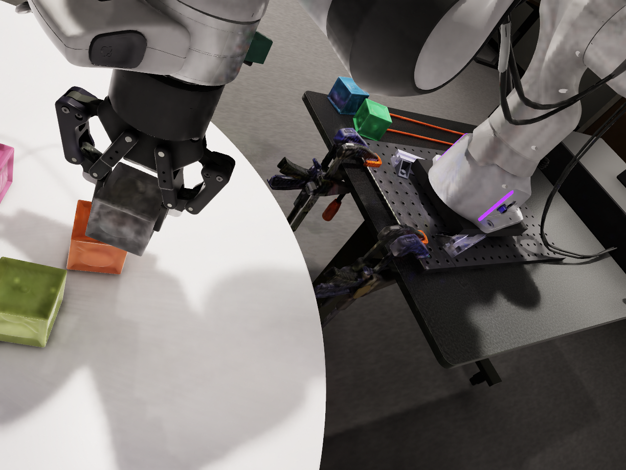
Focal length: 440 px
**The grey toy block seen at (123, 220) — depth, in cm?**
about 39.3 cm

**Tell me how far into the scene the green toy block seen at (370, 125) sits, measured from the camera. Report lengths in cm.**
about 88.3 cm

**Depth reading at pixel (552, 459), in cm?**
about 164.8 cm

**what is distance of pixel (316, 364) to the camera
Report lengths in cm.**
about 53.5 cm

**In the actual world, the green toy block seen at (370, 125) is how far from pixel (493, 450), in cm?**
about 128.4 cm

**What depth would a depth sensor at the camera report for pixel (603, 303), in cm?**
about 93.8 cm

**What's the length of the vector from pixel (603, 303) to the grey toy block seen at (123, 220), in cm?**
about 96.8 cm

